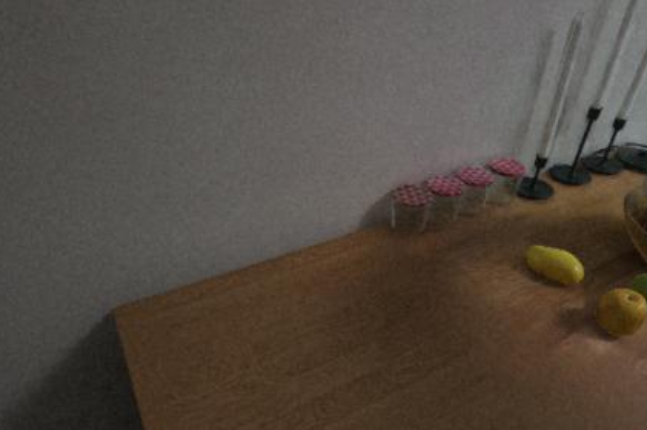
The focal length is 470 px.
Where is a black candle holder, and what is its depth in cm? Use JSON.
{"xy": [534, 192], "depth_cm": 123.3}
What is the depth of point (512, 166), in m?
1.16
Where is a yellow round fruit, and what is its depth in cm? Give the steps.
Position in the image: (623, 312)
Opposite edges: (604, 329), (639, 294)
Apparent span = √((639 − 604)² + (329 − 294)²) = 49 px
Real span ≈ 8.4 cm
Depth = focal length × real span / apparent span = 470 × 8.4 / 49 = 80.6 cm
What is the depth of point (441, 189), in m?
1.06
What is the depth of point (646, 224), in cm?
99.9
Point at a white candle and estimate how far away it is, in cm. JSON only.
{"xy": [560, 100], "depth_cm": 110.4}
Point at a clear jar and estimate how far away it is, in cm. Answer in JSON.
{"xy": [440, 209], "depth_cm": 107.6}
